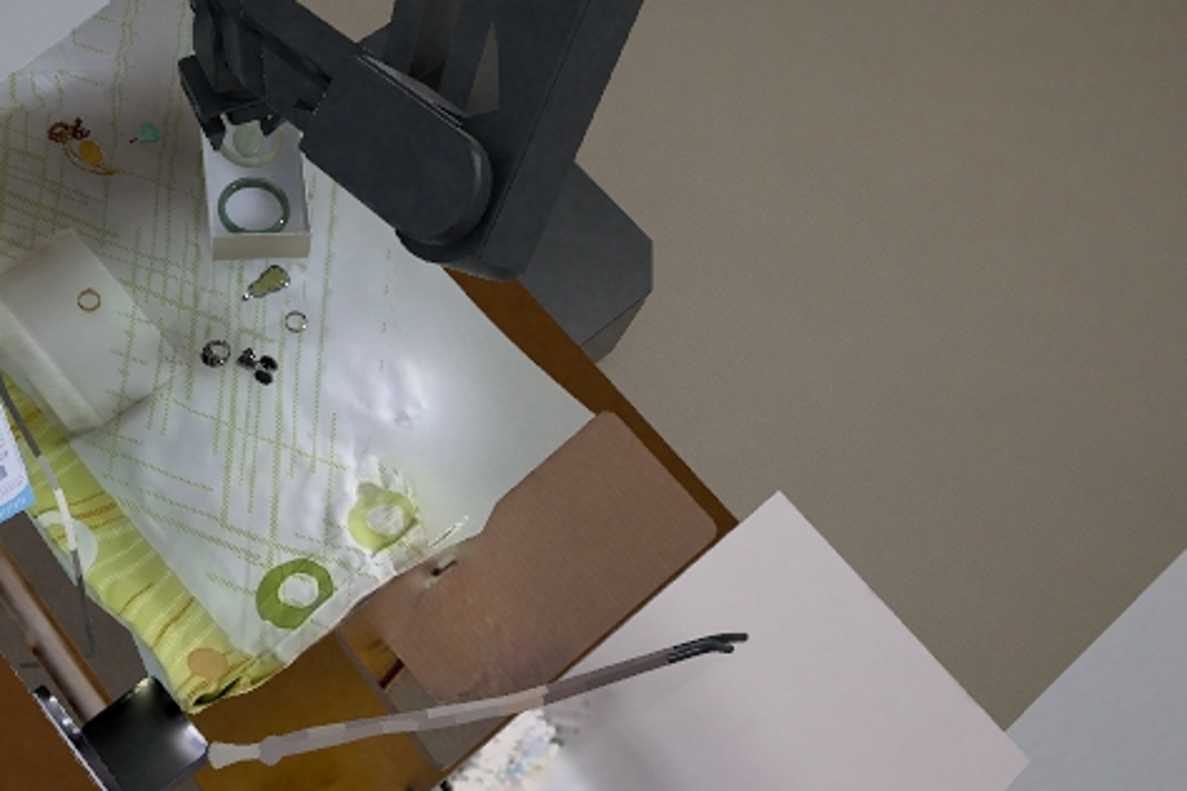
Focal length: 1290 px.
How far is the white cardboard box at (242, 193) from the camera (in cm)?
131.6
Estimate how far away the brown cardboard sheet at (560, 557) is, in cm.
124.8
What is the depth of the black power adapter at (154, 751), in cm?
82.8
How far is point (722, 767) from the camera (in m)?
1.029
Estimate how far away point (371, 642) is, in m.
1.134
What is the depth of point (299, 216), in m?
1.316
